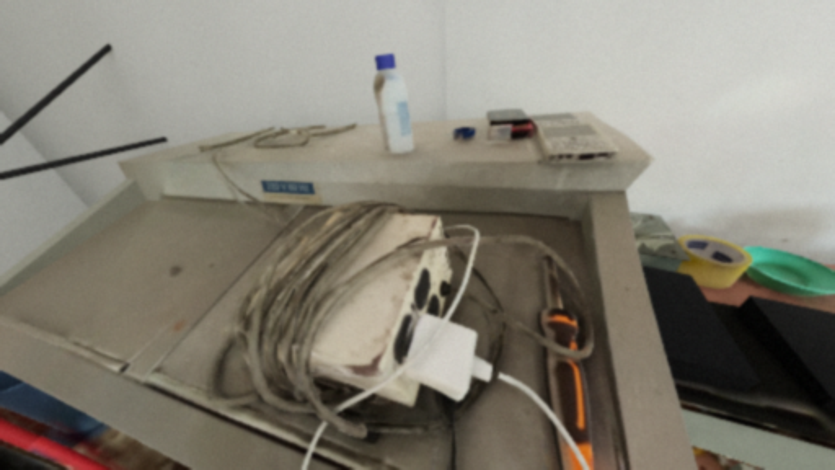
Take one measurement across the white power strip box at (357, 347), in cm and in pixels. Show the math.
Actual size ~ 19.0 cm
Edges: (335, 428), (398, 204)
Size in pixels = sqrt((398 - 335)**2 + (428 - 204)**2) = 233 px
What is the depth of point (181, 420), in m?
0.249
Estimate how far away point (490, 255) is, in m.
0.324
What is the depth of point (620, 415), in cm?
18.9
